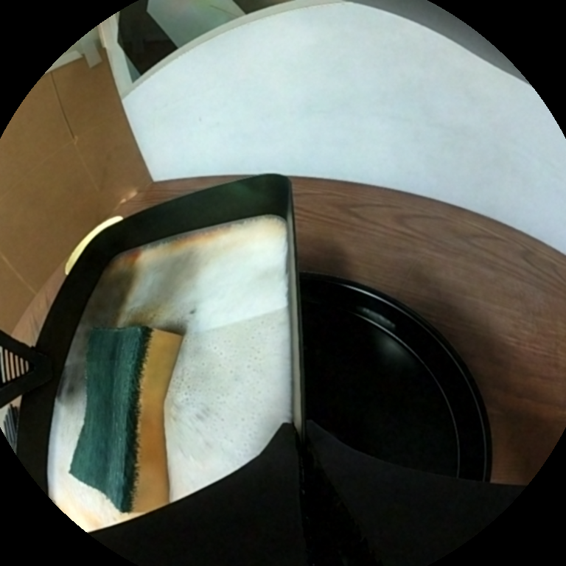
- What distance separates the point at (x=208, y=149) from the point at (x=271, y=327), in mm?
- Approximately 554 mm.
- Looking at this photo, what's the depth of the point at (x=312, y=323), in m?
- Roughly 0.198 m from the viewpoint.
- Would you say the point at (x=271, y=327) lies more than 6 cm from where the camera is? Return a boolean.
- true
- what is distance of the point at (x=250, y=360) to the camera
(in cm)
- That's 9.0 cm.
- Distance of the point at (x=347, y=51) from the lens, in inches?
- Looks like 7.7 in.
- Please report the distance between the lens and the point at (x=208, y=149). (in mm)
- Around 472 mm.
